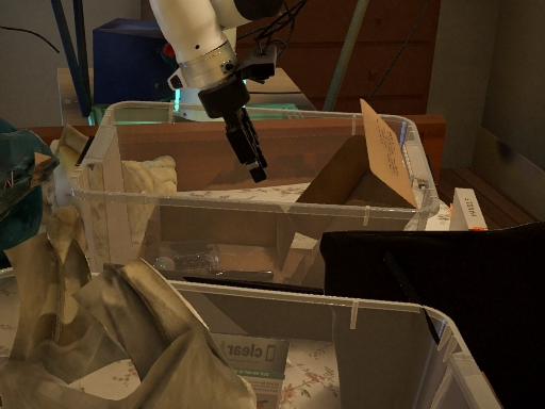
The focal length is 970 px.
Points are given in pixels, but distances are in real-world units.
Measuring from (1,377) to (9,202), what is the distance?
0.672 metres

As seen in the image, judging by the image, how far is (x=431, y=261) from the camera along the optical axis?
1.227 meters

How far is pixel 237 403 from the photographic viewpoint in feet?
2.786

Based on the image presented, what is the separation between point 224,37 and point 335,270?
0.462m

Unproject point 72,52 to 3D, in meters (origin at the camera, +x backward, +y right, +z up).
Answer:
(-2.204, -0.453, 0.344)

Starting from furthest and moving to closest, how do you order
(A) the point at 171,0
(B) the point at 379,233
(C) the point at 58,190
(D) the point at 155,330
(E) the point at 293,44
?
(E) the point at 293,44 → (C) the point at 58,190 → (A) the point at 171,0 → (B) the point at 379,233 → (D) the point at 155,330

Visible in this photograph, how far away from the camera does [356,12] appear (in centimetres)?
228.9

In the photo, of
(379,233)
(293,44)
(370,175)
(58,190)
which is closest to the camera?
(379,233)

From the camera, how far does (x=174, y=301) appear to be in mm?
794

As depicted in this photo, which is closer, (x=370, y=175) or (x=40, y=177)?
(x=40, y=177)

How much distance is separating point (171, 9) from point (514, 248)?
2.074 ft

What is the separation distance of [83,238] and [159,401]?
3.298ft

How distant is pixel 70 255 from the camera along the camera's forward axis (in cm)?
84.4

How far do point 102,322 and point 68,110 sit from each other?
1699mm

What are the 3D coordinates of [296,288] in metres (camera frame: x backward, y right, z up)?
(-1.464, 0.036, -0.126)

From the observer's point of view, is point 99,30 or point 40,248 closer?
point 40,248

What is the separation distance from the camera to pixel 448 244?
1.226 m

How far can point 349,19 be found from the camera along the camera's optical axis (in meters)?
3.354

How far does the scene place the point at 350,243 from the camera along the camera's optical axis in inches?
48.61

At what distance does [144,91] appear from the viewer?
7.865 feet

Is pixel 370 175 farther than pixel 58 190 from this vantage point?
No

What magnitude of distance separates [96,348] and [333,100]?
1.529 meters

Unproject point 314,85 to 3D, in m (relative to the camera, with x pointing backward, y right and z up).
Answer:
(-3.417, 0.148, 0.418)
